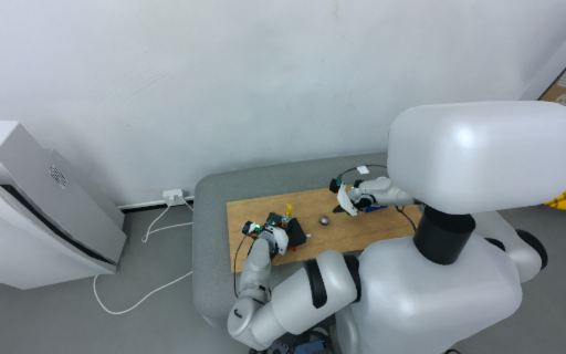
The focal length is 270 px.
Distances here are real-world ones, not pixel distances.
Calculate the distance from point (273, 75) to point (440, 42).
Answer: 63.2 cm
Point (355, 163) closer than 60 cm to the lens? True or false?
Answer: false
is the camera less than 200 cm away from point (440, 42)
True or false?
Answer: true
